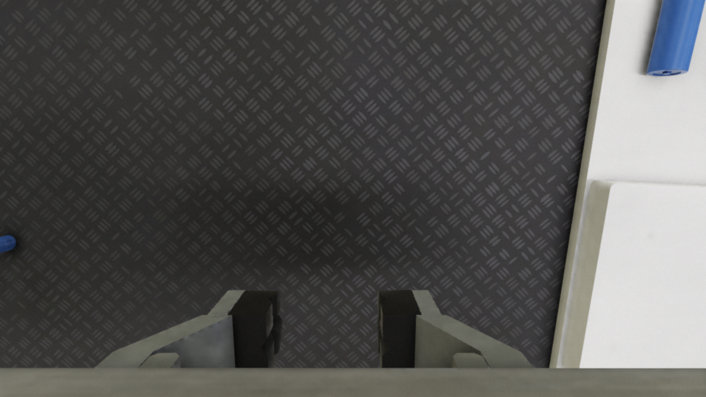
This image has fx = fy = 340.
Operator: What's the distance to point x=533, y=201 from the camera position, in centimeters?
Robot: 18.1 cm
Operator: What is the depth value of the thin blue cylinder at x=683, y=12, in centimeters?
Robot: 14.7 cm
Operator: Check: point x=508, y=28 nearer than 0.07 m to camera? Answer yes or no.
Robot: no
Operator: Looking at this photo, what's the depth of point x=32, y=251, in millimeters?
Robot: 185 mm
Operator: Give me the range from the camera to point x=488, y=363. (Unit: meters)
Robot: 0.062 m
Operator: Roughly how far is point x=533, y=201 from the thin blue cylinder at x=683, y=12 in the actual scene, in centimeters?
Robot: 10.1 cm
